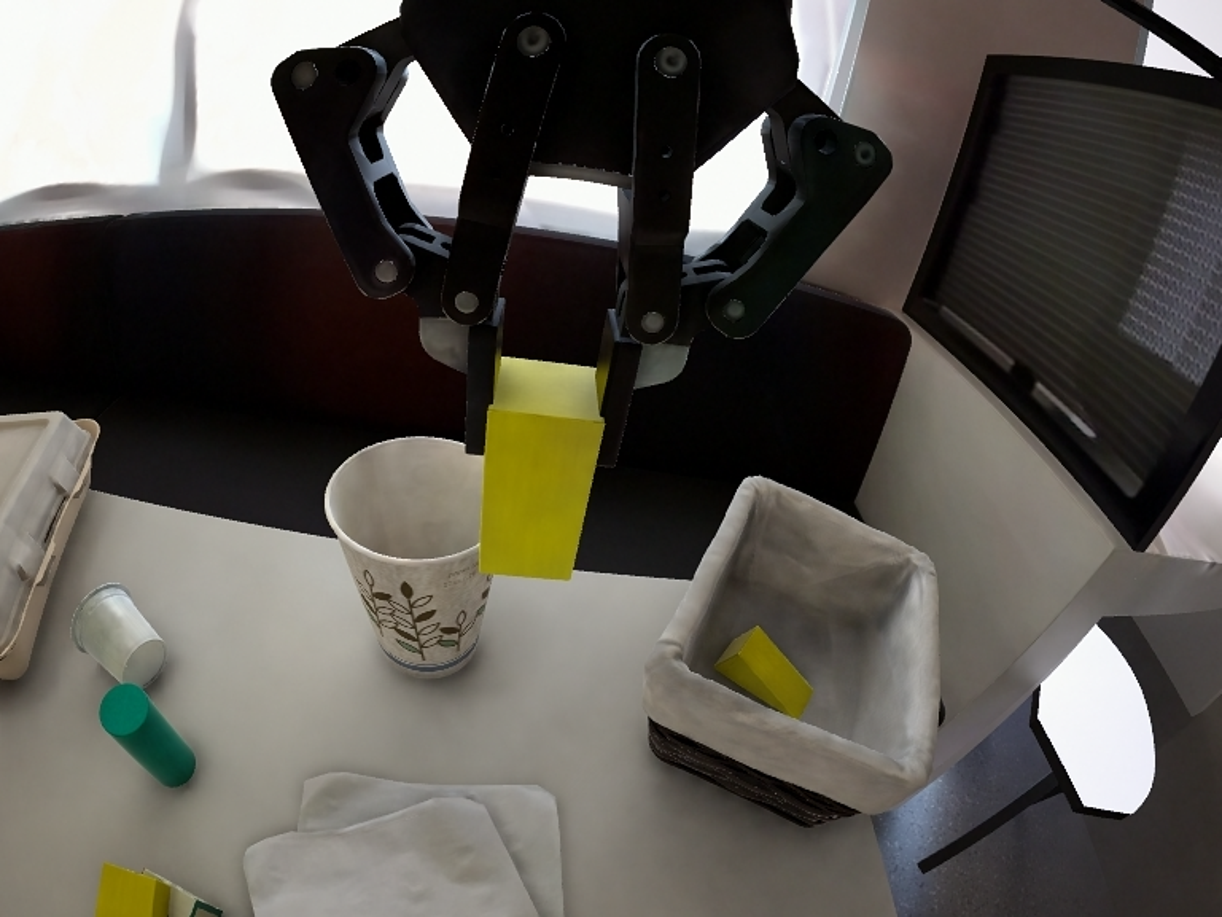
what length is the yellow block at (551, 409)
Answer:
approximately 66 mm
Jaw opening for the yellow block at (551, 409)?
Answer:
approximately 29 mm
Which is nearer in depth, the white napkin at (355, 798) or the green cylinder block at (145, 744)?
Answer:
the green cylinder block
